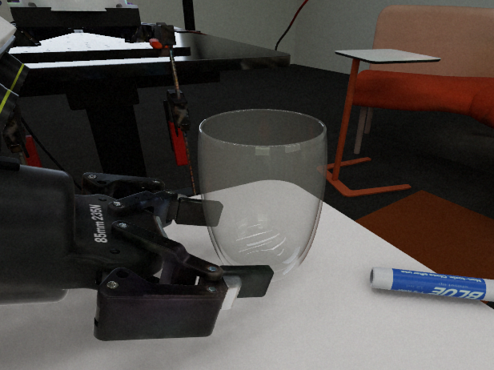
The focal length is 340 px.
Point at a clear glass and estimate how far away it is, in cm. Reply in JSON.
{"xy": [278, 228], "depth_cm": 21.0}
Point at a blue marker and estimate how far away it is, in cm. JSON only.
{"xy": [483, 293], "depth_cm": 24.1}
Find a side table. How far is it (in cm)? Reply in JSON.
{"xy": [408, 57], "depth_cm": 149.2}
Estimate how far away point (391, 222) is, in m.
1.534
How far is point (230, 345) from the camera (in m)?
0.215
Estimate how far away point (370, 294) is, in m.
0.255
